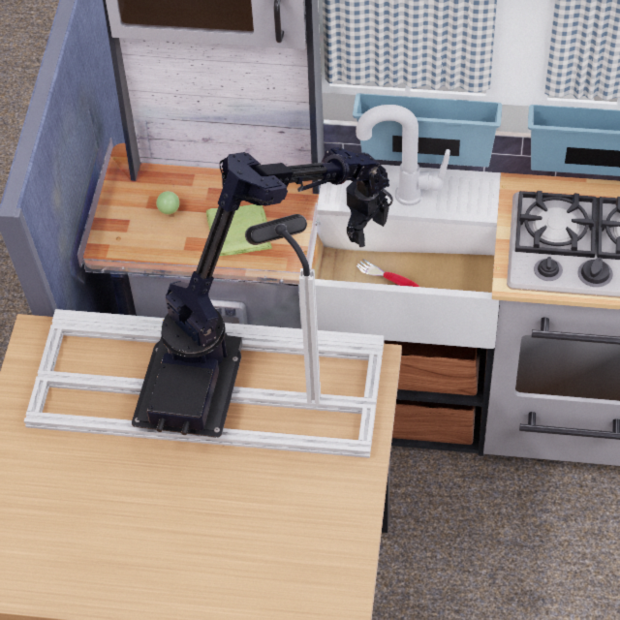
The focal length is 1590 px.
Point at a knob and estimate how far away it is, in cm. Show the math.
Position in the image: (594, 274)
Opposite edges: (586, 261), (604, 281)
Apparent size = √((604 - 586)² + (281 - 261)²) = 27 px
Actual size ≈ 4.7 cm
Distance = focal length · actual size / apparent size = 1590 · 4.7 / 27 = 276.8 cm
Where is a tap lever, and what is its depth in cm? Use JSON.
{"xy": [432, 180], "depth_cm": 278.2}
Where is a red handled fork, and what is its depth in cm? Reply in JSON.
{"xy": [401, 282], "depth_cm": 282.8}
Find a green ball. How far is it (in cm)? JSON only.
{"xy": [165, 204], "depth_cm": 279.7}
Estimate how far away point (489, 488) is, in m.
3.073
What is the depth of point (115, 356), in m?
2.652
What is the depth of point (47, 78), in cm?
269.9
